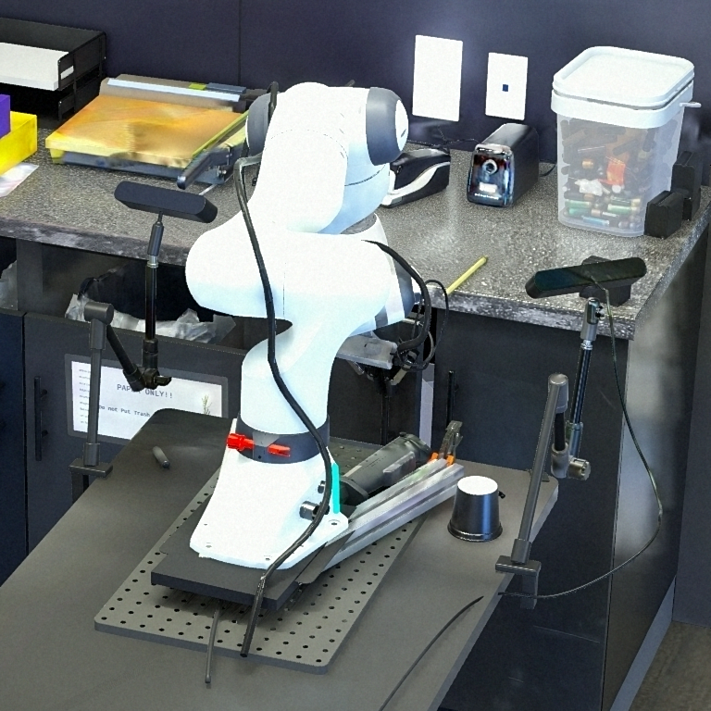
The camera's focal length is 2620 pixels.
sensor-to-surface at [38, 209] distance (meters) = 4.3
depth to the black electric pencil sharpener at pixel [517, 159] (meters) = 4.4
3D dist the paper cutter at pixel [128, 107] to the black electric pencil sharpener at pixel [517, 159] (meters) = 0.7
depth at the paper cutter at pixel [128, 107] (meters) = 4.7
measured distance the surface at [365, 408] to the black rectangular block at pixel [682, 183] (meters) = 0.7
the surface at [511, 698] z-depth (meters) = 4.3
